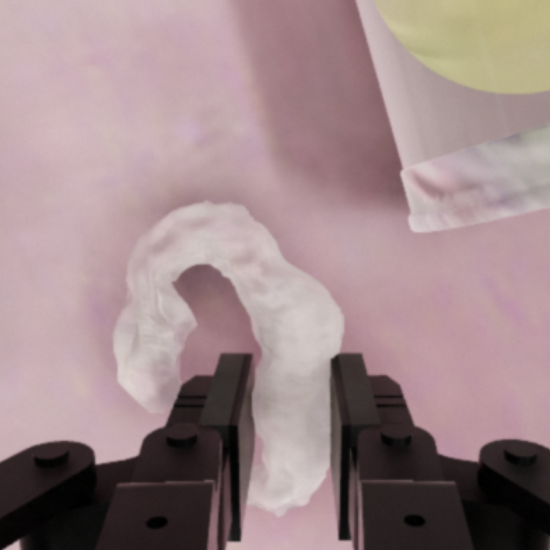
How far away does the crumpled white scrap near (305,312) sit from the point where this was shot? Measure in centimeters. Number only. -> 14.9
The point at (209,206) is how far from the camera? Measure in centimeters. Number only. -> 15.3
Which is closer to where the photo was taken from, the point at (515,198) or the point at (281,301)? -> point at (515,198)
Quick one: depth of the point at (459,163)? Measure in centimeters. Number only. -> 12.6
